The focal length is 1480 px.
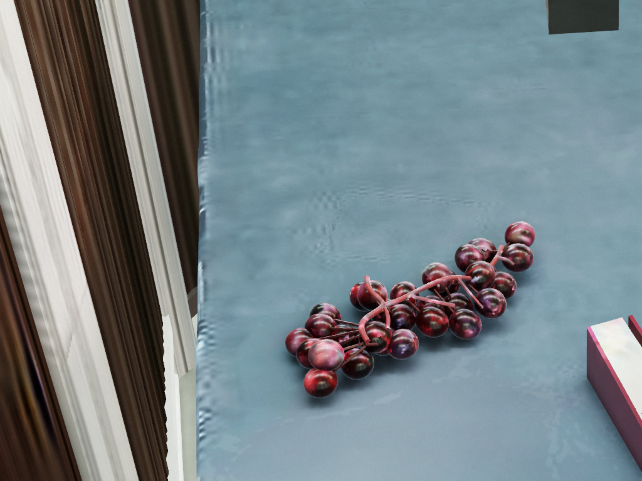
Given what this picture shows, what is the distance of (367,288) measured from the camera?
2.752ft

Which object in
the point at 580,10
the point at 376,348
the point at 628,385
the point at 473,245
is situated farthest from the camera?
the point at 473,245

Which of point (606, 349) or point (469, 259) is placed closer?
point (606, 349)

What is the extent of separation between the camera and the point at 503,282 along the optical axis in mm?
856

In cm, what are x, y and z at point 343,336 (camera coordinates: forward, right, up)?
(83.2, 1.3, -5.4)

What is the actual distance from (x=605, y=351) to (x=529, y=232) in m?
0.12

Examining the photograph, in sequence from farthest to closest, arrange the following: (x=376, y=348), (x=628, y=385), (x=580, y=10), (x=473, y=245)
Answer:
(x=473, y=245)
(x=376, y=348)
(x=628, y=385)
(x=580, y=10)

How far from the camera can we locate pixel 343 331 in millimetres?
834

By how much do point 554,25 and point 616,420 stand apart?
0.999ft

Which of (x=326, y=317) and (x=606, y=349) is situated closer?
(x=606, y=349)

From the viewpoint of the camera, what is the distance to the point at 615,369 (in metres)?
0.77

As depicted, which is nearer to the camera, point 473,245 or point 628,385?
point 628,385

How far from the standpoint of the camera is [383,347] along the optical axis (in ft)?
2.69

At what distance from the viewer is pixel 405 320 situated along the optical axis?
0.84m

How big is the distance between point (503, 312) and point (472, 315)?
0.02 meters

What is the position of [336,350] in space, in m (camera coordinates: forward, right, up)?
(0.807, 0.008, -0.060)

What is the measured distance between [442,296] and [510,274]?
0.135 feet

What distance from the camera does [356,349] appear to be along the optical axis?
0.82 meters

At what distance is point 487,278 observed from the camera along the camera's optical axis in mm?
847

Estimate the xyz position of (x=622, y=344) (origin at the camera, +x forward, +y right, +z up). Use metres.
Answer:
(0.778, 0.158, -0.055)

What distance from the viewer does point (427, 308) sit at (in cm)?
83.5

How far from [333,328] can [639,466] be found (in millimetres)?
186
